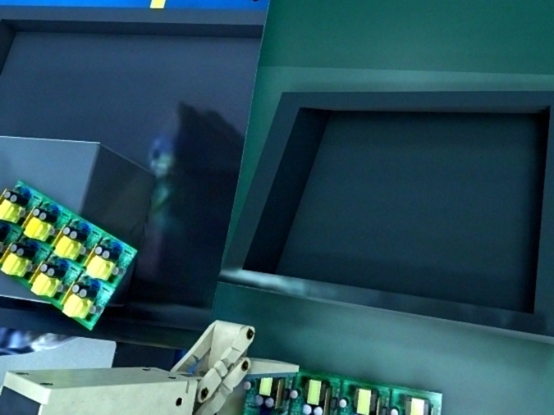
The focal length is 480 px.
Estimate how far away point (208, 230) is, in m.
0.542
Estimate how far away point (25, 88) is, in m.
0.634
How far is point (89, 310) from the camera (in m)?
0.404
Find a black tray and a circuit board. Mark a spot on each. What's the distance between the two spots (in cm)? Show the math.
Black tray: at (444, 182), depth ≈ 40.6 cm
Circuit board: at (86, 235), depth ≈ 43.4 cm
Gap in the image plane ≈ 32.3 cm
Depth gap = 43.4 - 40.6 = 2.8 cm
Total distance = √(gap in the image plane² + depth gap²) = √(32.3² + 2.8²) = 32.4 cm
